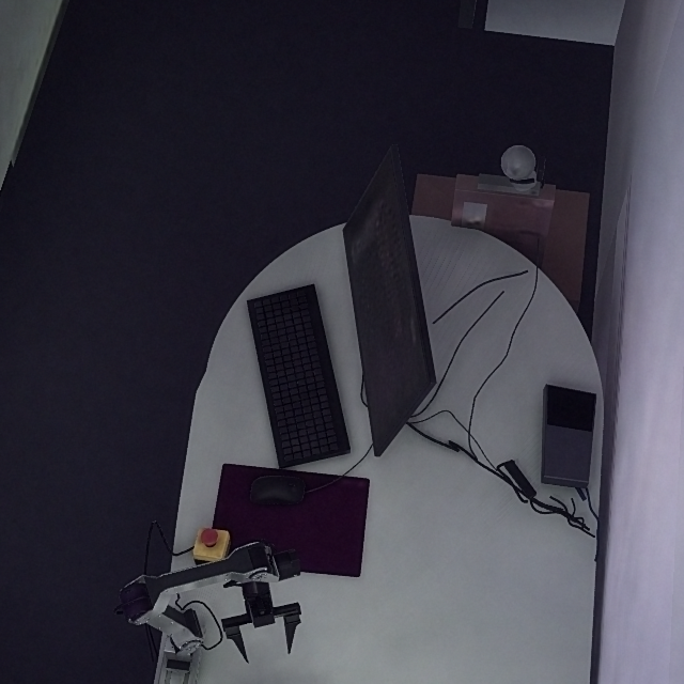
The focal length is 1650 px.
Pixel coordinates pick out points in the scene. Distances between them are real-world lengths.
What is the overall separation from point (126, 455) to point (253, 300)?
33.53 inches

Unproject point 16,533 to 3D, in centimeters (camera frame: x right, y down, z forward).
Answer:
(-91.4, 53.9, 464.4)

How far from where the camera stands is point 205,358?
492.0 centimetres

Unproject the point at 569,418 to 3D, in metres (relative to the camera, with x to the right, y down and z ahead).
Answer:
(0.543, 0.183, 3.951)

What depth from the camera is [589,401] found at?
3974 millimetres

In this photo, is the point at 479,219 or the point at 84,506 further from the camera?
the point at 84,506

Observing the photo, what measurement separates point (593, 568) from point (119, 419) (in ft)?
5.283

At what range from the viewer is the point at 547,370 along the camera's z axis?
4075 mm

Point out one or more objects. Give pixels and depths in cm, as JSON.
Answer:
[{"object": "mouse", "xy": [289, 492], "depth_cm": 387.4}, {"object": "keyboard", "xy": [286, 352], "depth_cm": 406.7}, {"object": "black box", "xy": [571, 463], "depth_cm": 389.5}]

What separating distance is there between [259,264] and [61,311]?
61.7 centimetres

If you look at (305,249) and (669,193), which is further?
(305,249)

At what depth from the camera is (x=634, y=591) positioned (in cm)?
333.1

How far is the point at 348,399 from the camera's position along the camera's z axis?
158.68 inches

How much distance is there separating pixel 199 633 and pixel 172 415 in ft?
4.464

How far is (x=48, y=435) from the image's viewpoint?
15.723 ft

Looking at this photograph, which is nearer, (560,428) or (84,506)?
(560,428)

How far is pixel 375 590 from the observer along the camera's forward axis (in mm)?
3794

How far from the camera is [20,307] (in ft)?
16.396
